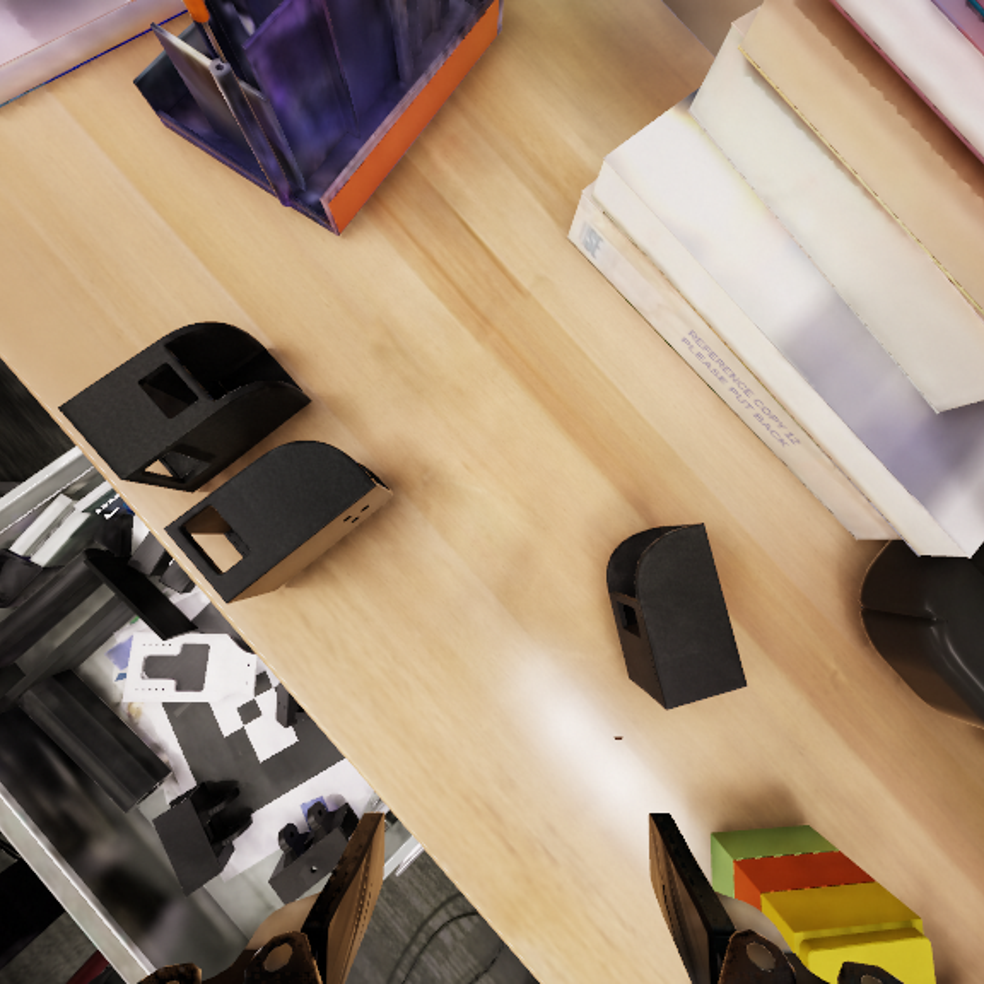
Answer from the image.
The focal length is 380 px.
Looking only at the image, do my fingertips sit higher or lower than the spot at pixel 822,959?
Higher.
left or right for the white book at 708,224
right
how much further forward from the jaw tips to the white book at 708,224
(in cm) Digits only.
5
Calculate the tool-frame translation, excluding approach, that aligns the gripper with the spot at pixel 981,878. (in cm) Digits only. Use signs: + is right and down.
[29, 12]
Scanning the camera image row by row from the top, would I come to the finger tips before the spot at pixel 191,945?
Yes.
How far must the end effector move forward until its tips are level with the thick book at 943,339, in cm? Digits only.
3
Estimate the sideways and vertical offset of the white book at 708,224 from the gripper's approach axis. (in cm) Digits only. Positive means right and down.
[10, -26]
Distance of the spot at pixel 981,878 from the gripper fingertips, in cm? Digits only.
33
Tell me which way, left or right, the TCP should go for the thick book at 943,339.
right
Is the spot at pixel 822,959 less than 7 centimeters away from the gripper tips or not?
No.
